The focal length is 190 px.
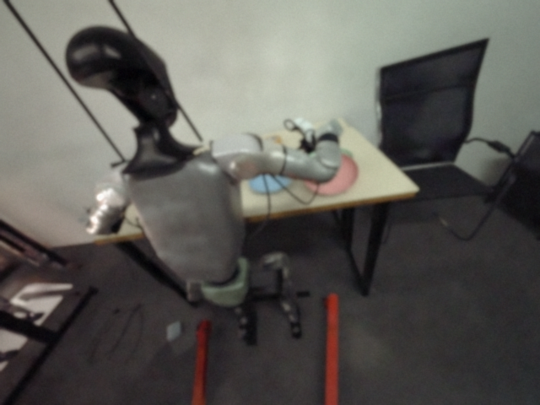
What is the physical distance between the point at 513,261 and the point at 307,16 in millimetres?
1708

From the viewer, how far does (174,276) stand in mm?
1485

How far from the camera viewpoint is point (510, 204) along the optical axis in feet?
4.010

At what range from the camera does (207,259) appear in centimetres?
41.0

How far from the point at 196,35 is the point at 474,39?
4.611ft

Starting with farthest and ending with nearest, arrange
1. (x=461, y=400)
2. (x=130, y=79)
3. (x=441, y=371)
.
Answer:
1. (x=441, y=371)
2. (x=461, y=400)
3. (x=130, y=79)

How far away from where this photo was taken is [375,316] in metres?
0.995

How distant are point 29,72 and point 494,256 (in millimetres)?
2893

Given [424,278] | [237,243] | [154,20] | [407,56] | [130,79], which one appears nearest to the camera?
[130,79]

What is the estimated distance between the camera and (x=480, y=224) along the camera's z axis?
1.032 metres

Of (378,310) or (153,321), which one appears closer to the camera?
(378,310)

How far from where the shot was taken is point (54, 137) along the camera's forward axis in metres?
1.331

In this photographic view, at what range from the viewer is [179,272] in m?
0.438

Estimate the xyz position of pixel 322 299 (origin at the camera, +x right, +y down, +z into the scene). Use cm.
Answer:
(29.6, 54.2, 105.4)

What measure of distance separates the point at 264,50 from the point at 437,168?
3.924 feet

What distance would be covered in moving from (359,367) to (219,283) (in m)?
0.849

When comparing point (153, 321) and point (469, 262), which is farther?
point (153, 321)

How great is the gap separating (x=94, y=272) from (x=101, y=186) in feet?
6.420

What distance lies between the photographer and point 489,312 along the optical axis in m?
0.907

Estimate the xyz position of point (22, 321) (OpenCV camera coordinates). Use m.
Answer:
(-1.458, 0.698, 1.105)

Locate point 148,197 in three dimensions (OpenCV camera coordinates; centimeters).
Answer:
(-23.1, -1.0, 35.6)

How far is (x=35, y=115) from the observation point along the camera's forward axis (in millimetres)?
1235

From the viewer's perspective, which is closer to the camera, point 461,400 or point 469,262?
point 461,400
